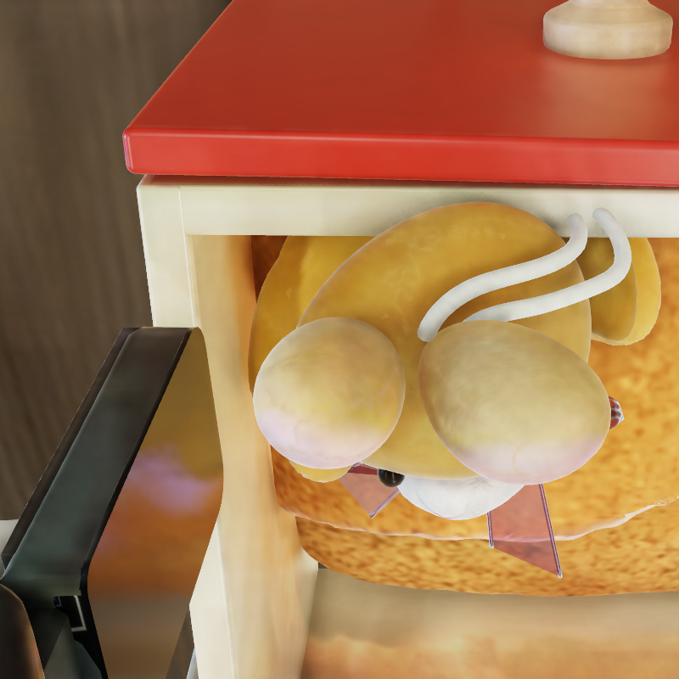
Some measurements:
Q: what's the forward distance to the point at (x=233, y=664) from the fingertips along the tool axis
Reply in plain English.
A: About 0.9 cm, forward only.
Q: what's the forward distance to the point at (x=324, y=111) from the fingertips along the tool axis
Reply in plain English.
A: About 2.3 cm, forward only.
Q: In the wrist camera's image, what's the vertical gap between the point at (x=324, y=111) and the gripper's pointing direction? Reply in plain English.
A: The point at (x=324, y=111) is 2.1 cm up.
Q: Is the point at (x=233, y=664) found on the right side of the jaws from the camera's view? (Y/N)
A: N
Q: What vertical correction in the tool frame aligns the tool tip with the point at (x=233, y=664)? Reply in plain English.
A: Should be 5.3 cm down.
